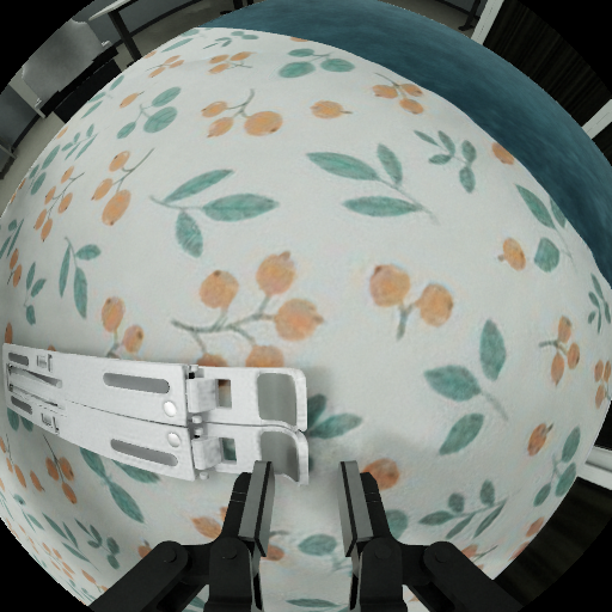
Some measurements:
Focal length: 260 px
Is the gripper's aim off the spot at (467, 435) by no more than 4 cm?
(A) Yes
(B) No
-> (B) No
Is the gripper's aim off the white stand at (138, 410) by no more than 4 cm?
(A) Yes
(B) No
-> (B) No
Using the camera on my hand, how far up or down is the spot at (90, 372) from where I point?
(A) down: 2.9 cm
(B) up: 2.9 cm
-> (B) up: 2.9 cm
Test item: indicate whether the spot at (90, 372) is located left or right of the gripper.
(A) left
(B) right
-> (A) left
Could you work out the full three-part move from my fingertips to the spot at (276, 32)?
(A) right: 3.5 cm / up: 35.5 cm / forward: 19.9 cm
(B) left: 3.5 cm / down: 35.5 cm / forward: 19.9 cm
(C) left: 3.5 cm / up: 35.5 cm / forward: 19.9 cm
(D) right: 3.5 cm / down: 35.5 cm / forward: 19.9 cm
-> (C) left: 3.5 cm / up: 35.5 cm / forward: 19.9 cm
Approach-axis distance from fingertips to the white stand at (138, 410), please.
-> 2.1 cm
